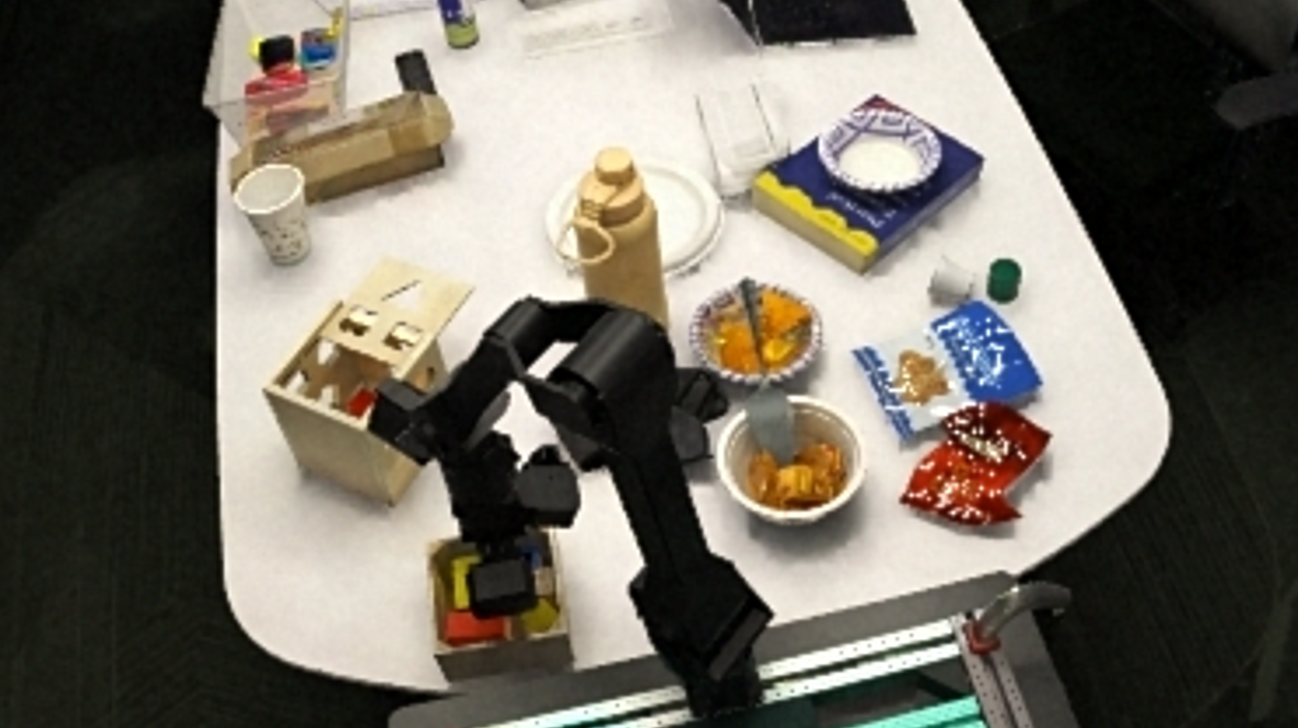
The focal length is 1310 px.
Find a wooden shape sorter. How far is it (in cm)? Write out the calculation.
Location: (376, 470)
Endpoints: (325, 477), (398, 259)
Size in pixels = √((398 - 325)² + (477 - 259)²) = 230 px
Actual size ≈ 25.7 cm
Depth = focal length × actual size / size in pixels = 1310 × 25.7 / 230 = 146.4 cm
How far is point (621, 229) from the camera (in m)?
1.35
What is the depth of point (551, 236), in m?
1.61
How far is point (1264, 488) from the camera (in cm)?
225.0
